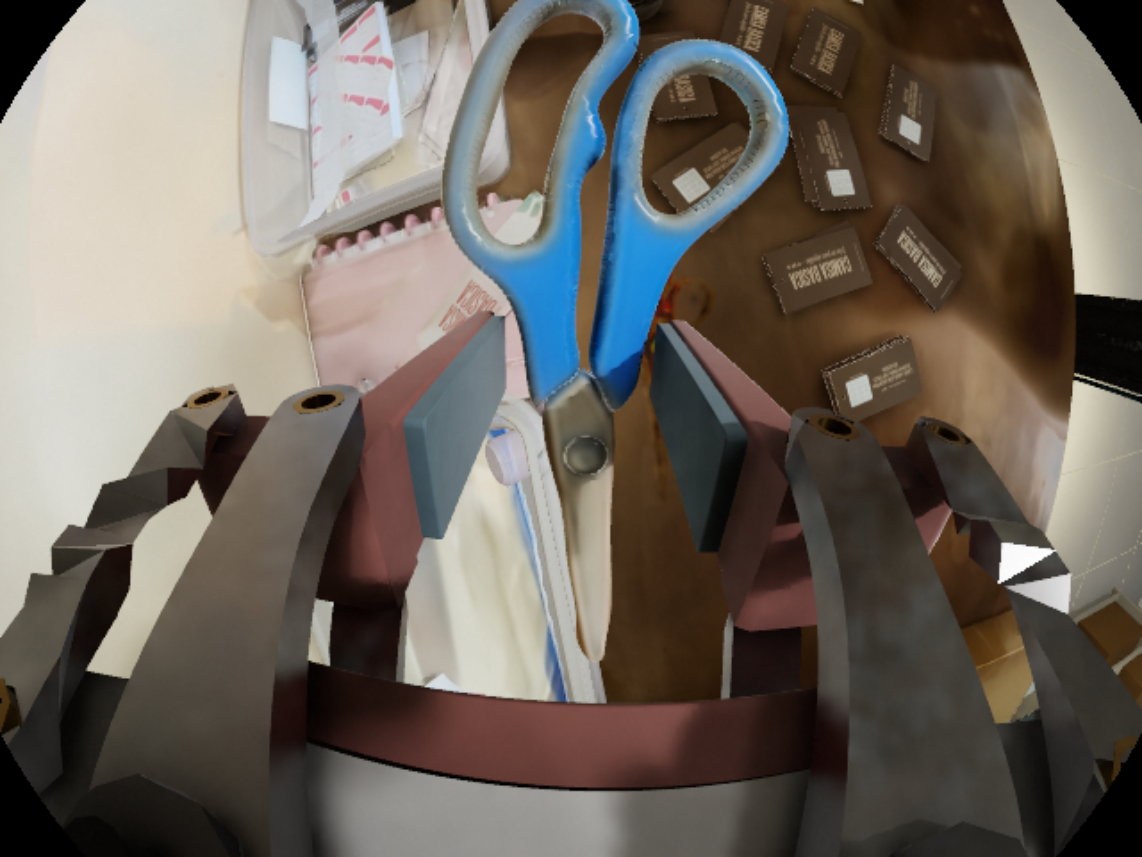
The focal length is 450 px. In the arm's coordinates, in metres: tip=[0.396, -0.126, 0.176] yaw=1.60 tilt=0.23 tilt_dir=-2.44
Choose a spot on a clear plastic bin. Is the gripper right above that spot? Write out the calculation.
Clear plastic bin: pixel (272, 63)
Going straight down, the gripper lands at: (626, 318)
Error right in the image ≈ -0.324 m
Error up in the image ≈ 0.254 m
Image right, in the arm's axes = (cos(yaw), sin(yaw)) = (cos(1.60), sin(1.60)) = (-0.029, 1.000)
Image up, in the arm's axes = (-sin(yaw), cos(yaw)) = (-1.000, -0.029)
Move = error right × image right + error up × image up = -0.324 × (-0.029, 1.000) + 0.254 × (-1.000, -0.029) = (-0.245, -0.331) m
Target = tip + move = (0.396, -0.126) + (-0.245, -0.331) = (0.151, -0.457) m
Length of the move = √((-0.245)² + (-0.331)²) = 0.412 m
Lined up (within 0.02 m)? 0.412 ≥ 0.02, so no
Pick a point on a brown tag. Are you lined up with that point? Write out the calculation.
Brown tag: pixel (803, 286)
Going straight down, the gripper lands at: (626, 318)
Error right in the image ≈ 0.143 m
Error up in the image ≈ 0.041 m
Image right, in the arm's axes = (cos(yaw), sin(yaw)) = (cos(1.60), sin(1.60)) = (-0.029, 1.000)
Image up, in the arm's axes = (-sin(yaw), cos(yaw)) = (-1.000, -0.029)
Move = error right × image right + error up × image up = 0.143 × (-0.029, 1.000) + 0.041 × (-1.000, -0.029) = (-0.045, 0.142) m
Target = tip + move = (0.396, -0.126) + (-0.045, 0.142) = (0.351, 0.016) m
Length of the move = √((-0.045)² + 0.142²) = 0.149 m
Lined up (within 0.02 m)? 0.149 ≥ 0.02, so no
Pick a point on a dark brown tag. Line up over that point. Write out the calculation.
Dark brown tag: pixel (832, 59)
Going straight down, the gripper lands at: (626, 318)
Error right in the image ≈ 0.175 m
Error up in the image ≈ 0.259 m
Image right, in the arm's axes = (cos(yaw), sin(yaw)) = (cos(1.60), sin(1.60)) = (-0.029, 1.000)
Image up, in the arm's axes = (-sin(yaw), cos(yaw)) = (-1.000, -0.029)
Move = error right × image right + error up × image up = 0.175 × (-0.029, 1.000) + 0.259 × (-1.000, -0.029) = (-0.264, 0.167) m
Target = tip + move = (0.396, -0.126) + (-0.264, 0.167) = (0.132, 0.041) m
Length of the move = √((-0.264)² + 0.167²) = 0.312 m
Lined up before moving (within 0.02 m)? 0.312 ≥ 0.02, so no
